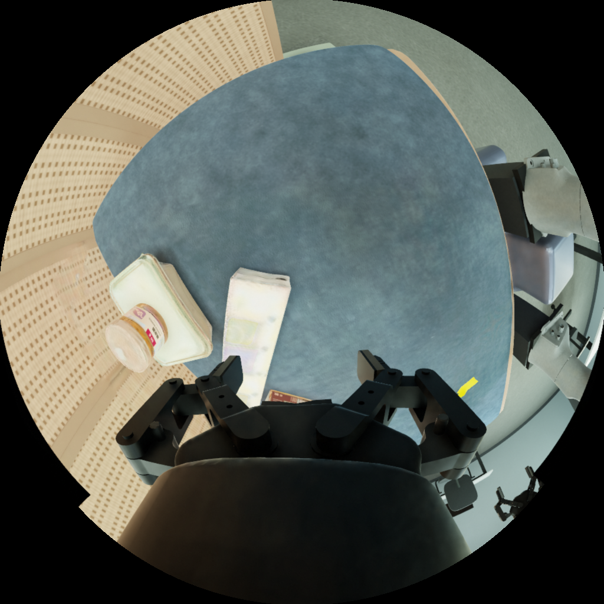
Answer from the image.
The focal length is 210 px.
- What distance is point [245, 220] from the camera at?
- around 28.1 cm
- What is the depth value of the jar at [157, 336]?
- around 27.2 cm
- How far apart, point to point, are point [340, 379] and the jar at [157, 336]?
- around 34.9 cm
- Point [234, 102] or point [340, 379]: which one is nearer the camera?
- point [234, 102]
- Depth reading at the cream container at [197, 316]?
- around 32.4 cm
- Point [245, 220] and point [134, 376]: distance?
- around 59.6 cm
- So which is further, point [134, 376] or point [235, 99]?
- point [134, 376]
